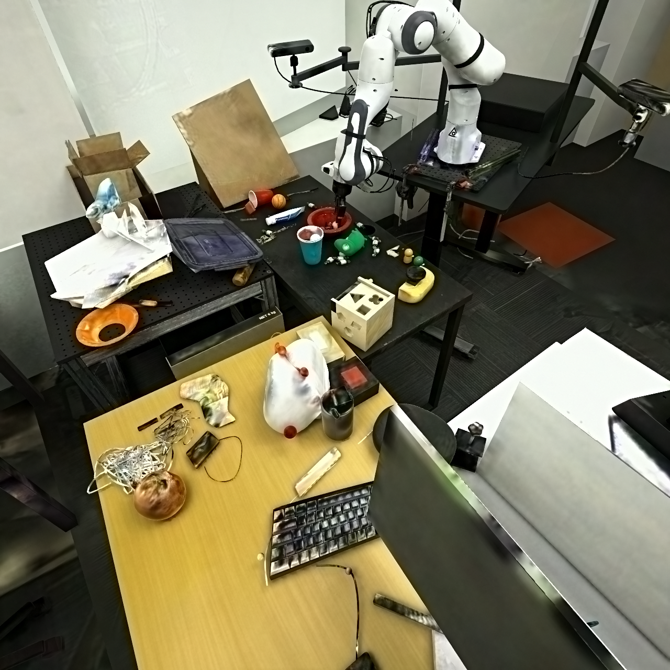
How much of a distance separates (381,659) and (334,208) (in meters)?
1.511

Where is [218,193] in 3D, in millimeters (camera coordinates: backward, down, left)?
(-1845, -600, 493)

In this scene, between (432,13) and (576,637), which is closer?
(576,637)

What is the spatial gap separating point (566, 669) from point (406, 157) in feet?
5.713

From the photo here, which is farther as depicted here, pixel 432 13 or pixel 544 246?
pixel 544 246

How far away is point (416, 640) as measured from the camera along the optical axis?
2.775 feet

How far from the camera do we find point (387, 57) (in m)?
1.274

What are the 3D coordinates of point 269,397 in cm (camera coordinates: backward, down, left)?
(-104.8, 15.1, 15.7)

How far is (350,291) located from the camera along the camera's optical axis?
4.451 feet

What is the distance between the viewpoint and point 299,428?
1.126 m

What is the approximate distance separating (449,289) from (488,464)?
25.77 inches

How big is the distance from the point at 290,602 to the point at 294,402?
41.8cm

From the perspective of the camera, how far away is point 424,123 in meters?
2.047

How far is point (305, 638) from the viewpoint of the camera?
0.852 m

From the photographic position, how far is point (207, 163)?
1826 mm

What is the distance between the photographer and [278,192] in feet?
6.588

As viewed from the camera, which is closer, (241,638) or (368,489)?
(241,638)
